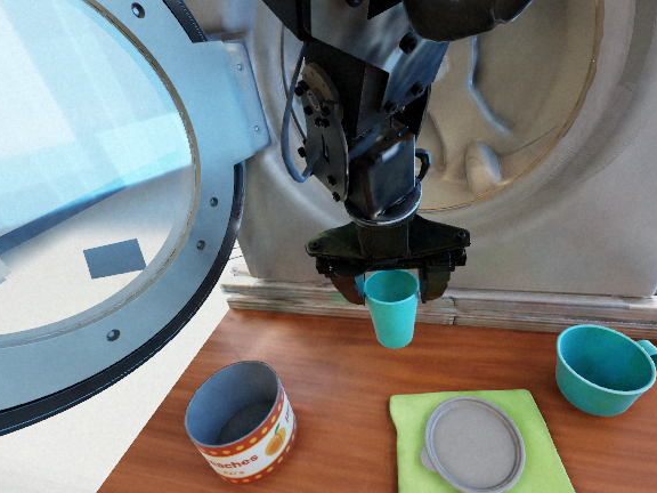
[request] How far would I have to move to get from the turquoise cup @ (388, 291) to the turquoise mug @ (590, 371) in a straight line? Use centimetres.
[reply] 17.3 cm
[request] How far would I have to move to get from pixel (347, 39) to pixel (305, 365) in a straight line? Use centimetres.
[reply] 29.1 cm
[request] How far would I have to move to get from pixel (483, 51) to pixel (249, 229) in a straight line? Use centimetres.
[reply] 27.7 cm
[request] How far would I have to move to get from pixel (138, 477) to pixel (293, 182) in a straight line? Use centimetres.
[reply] 25.4 cm
